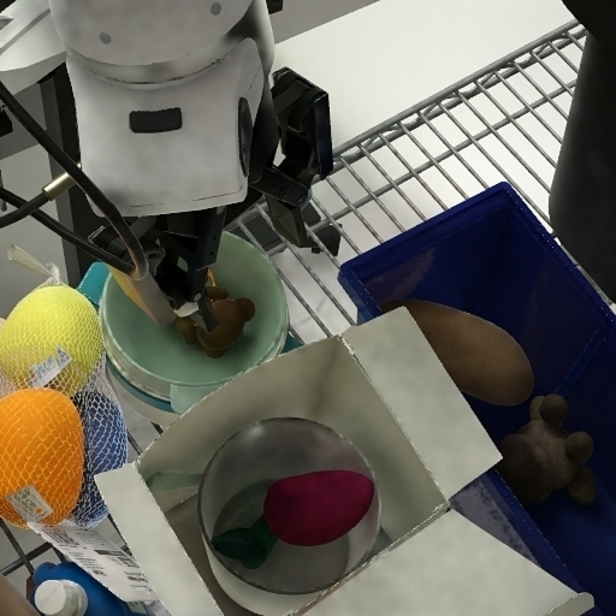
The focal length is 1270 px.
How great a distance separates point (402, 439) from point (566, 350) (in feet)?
0.516

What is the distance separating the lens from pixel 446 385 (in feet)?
2.406

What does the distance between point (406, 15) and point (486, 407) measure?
4.207 ft

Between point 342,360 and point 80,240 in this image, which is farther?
point 342,360

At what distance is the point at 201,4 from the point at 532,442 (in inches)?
17.19

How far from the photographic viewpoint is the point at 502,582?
0.637 meters

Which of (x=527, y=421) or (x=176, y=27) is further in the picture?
(x=527, y=421)

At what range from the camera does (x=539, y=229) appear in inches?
31.55

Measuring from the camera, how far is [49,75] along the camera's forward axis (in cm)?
60.6

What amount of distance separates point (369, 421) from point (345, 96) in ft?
4.095

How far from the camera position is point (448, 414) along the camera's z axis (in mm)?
727

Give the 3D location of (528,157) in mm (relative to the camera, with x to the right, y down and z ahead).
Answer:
(334, -229, 1926)

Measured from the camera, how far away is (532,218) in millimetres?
805

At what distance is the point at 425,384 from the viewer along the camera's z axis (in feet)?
2.415

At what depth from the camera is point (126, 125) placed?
0.512 metres

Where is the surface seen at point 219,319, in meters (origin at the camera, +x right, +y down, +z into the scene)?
(-0.059, 0.008, 0.845)

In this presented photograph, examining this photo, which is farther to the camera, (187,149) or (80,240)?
(80,240)
